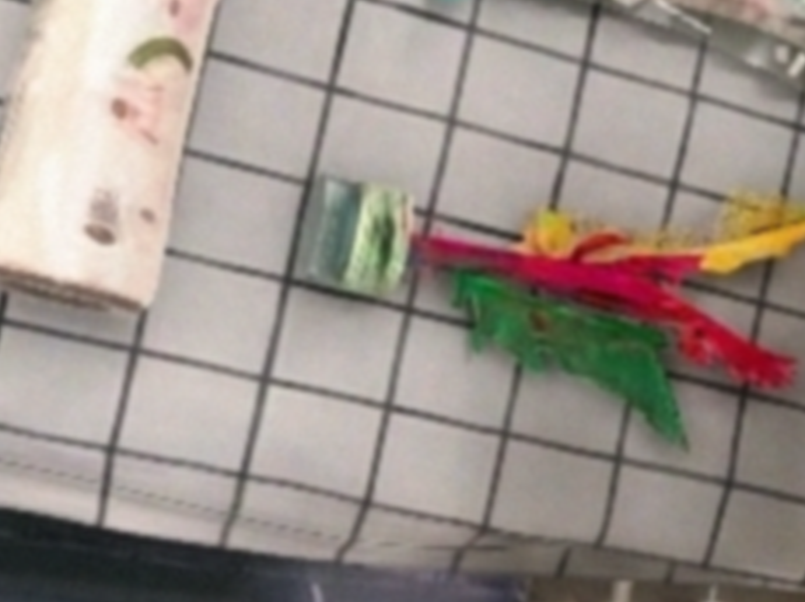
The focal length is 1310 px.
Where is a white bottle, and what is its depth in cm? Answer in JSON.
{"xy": [68, 159], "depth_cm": 41.3}
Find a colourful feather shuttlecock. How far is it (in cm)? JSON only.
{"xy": [596, 271], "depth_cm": 47.9}
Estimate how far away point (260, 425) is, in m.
0.489
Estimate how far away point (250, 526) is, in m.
0.516
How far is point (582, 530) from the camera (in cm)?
52.0
